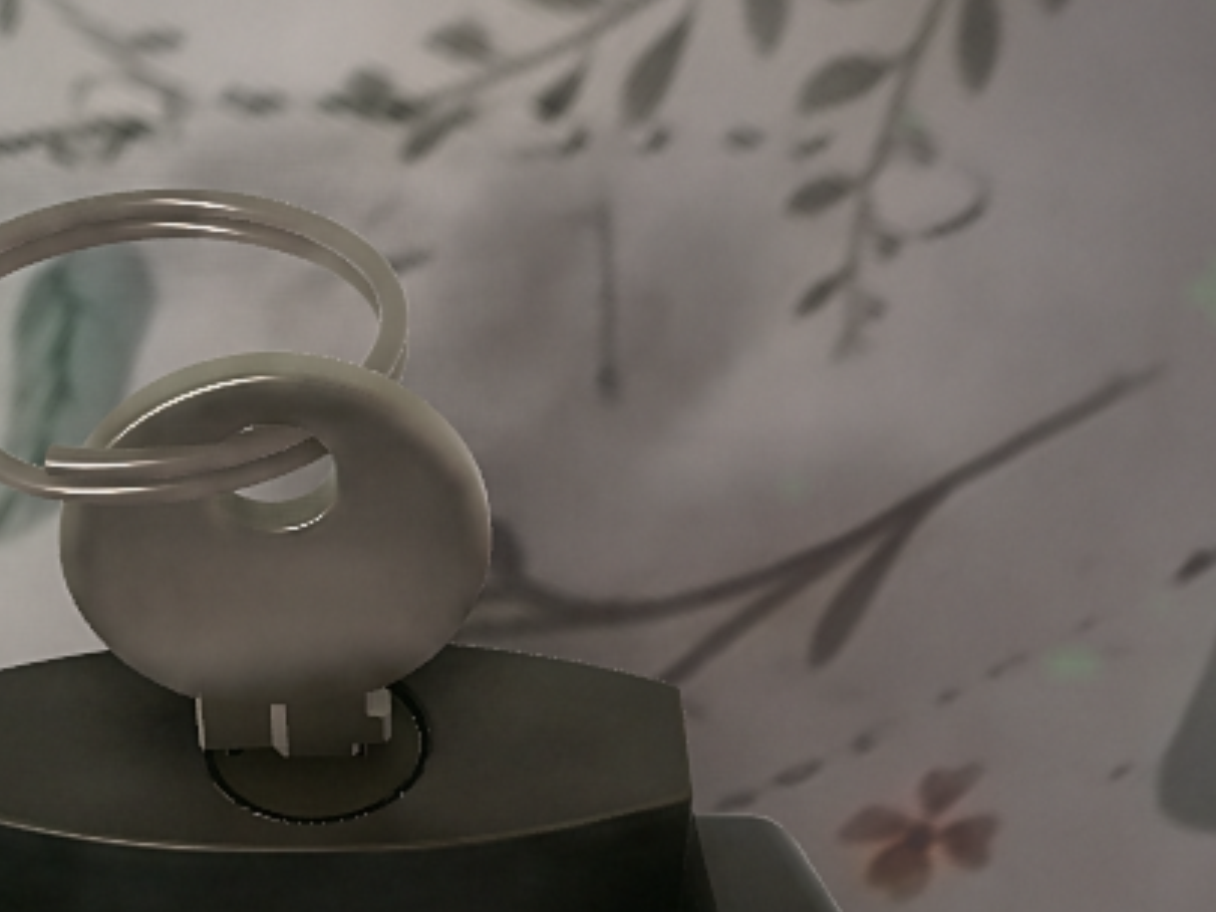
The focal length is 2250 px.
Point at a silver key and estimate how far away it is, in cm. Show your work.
Position in the image: (320, 630)
Endpoints: (66, 584), (400, 285)
Apparent size = sqrt((400 - 66)^2 + (584 - 285)^2) = 448 px
Real size ≈ 1.8 cm
Distance from the camera = focal length * real size / apparent size = 2250 * 1.8 / 448 = 9.0 cm
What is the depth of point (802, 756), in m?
0.140
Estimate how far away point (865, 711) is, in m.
0.138
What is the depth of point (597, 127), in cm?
11.1
